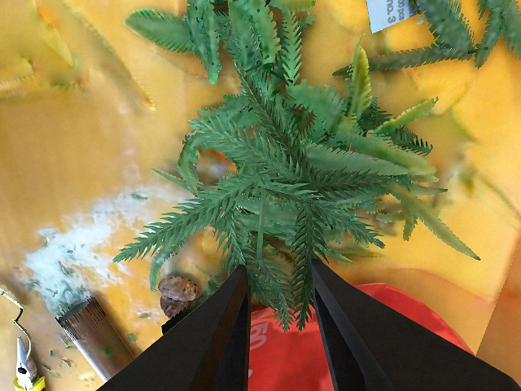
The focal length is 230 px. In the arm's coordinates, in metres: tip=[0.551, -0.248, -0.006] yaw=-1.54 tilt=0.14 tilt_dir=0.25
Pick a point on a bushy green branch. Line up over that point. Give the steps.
Bushy green branch: at (241, 19)
Where the gripper would land: (276, 222)
Gap right in the image ≈ -0.011 m
Gap up in the image ≈ 0.135 m
Image right, in the arm's axes = (cos(yaw), sin(yaw)) = (cos(-1.54), sin(-1.54)) = (0.031, -1.000)
Image up, in the arm's axes = (-sin(yaw), cos(yaw)) = (1.000, 0.031)
Move = gap right × image right + gap up × image up = -0.011 × (0.031, -1.000) + 0.135 × (1.000, 0.031) = (0.135, 0.015) m
Goal = tip + move = (0.551, -0.248) + (0.135, 0.015) = (0.686, -0.233) m
Distance to move = √(0.135² + 0.015²) = 0.136 m
Lined up before the move (within 0.02 m)? 0.136 ≥ 0.02, so no
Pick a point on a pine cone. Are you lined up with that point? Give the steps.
Pine cone: at (185, 290)
Where the gripper would land: (276, 222)
Gap right in the image ≈ -0.095 m
Gap up in the image ≈ -0.075 m
Image right, in the arm's axes = (cos(yaw), sin(yaw)) = (cos(-1.54), sin(-1.54)) = (0.031, -1.000)
Image up, in the arm's axes = (-sin(yaw), cos(yaw)) = (1.000, 0.031)
Move = gap right × image right + gap up × image up = -0.095 × (0.031, -1.000) + (-0.075) × (1.000, 0.031) = (-0.078, 0.093) m
Goal = tip + move = (0.551, -0.248) + (-0.078, 0.093) = (0.473, -0.155) m
Distance to move = √((-0.078)² + 0.093²) = 0.121 m
Lined up (within 0.02 m)? 0.121 ≥ 0.02, so no
